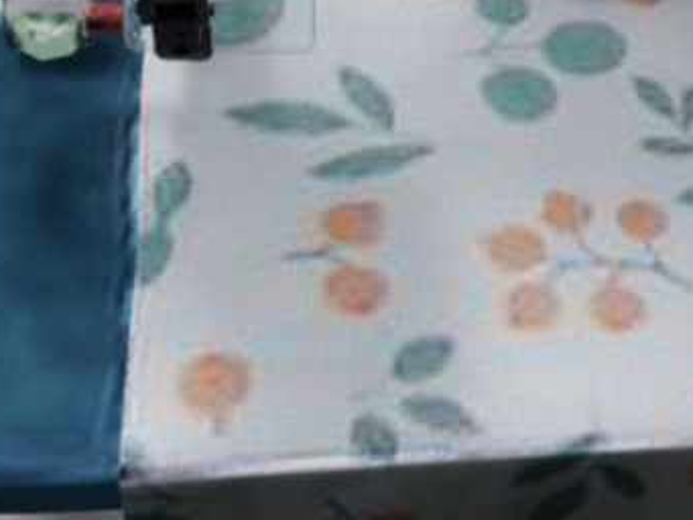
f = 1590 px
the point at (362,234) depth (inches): 23.7
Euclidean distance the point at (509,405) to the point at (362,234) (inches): 3.5
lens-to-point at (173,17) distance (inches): 22.1
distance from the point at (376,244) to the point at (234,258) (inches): 2.1
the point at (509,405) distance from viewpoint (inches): 22.2
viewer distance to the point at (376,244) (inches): 23.6
